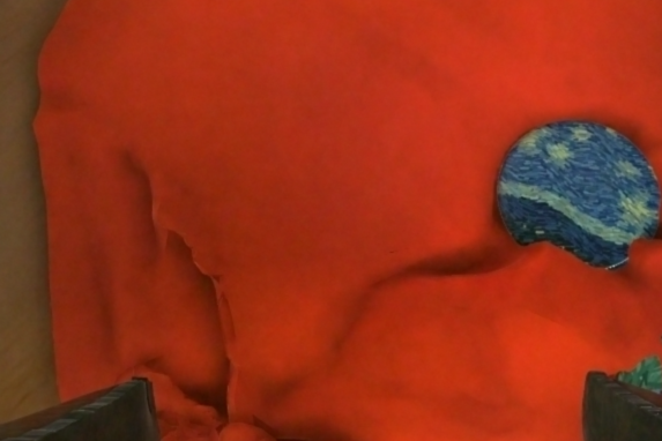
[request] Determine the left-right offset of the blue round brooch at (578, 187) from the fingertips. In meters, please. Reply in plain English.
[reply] 0.055 m to the right to line up with the blue round brooch at (578, 187).
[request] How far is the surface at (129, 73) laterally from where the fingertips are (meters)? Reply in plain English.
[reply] Around 0.060 m to the left.
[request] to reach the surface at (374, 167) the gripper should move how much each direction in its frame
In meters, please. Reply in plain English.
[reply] It's 0.001 m to the right, 0.025 m up and 0.068 m forward.
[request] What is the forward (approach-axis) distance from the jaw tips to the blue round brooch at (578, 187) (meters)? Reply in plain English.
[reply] Around 0.072 m to go.
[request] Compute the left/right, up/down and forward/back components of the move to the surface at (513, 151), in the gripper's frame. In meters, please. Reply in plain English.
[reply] Using the gripper's own axes, the move from the fingertips to the surface at (513, 151) is 0.039 m to the right, 0.027 m up and 0.079 m forward.
